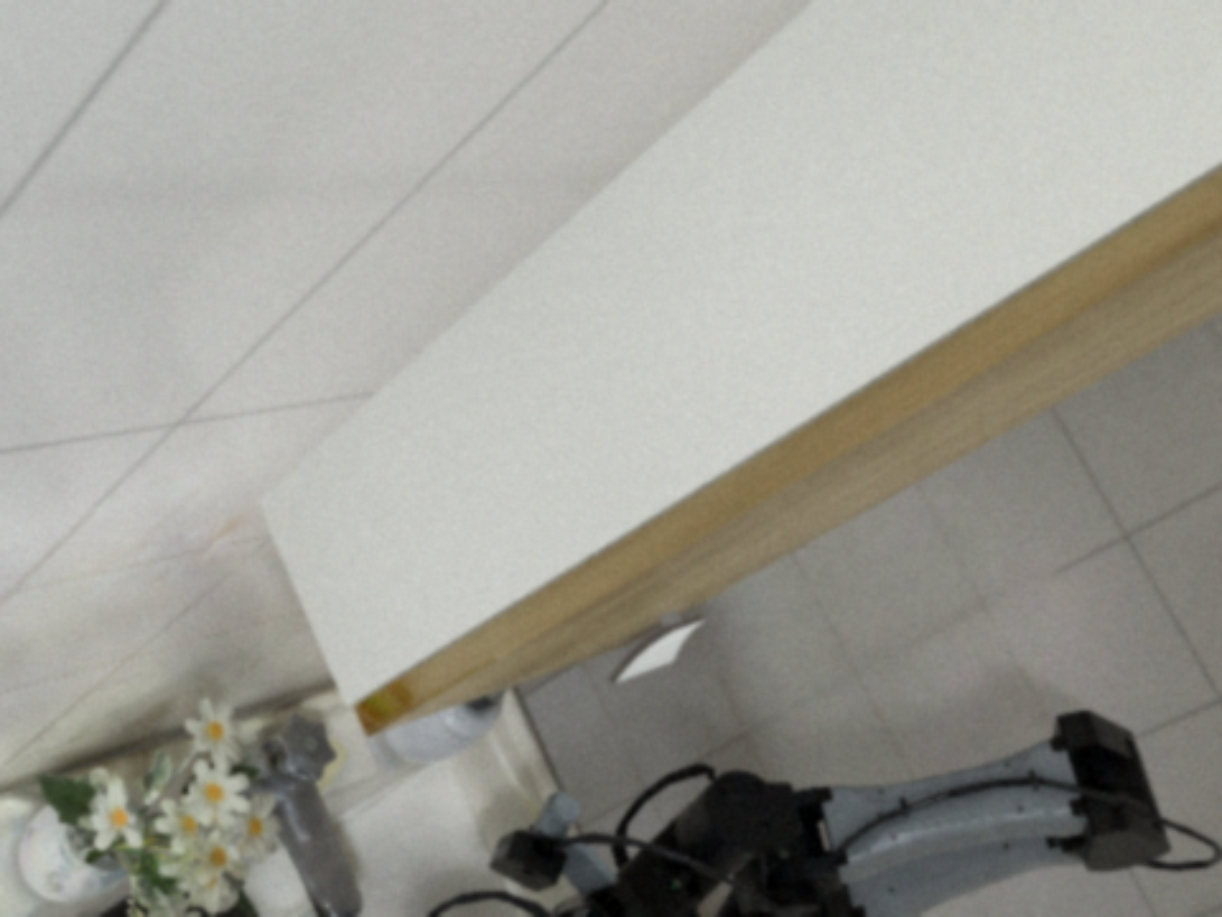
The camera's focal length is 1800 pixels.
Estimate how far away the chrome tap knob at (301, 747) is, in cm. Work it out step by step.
Actual span ≈ 4.8 cm
Edge pixels: (272, 737), (333, 759)
Span in the image = √((333 − 272)² + (759 − 737)²) = 65 px
Distance from the camera = focal length × actual span ÷ span in the image = 1800 × 4.8 ÷ 65 = 132.9 cm
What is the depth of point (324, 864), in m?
1.272
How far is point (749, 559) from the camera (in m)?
0.850
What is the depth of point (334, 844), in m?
1.286
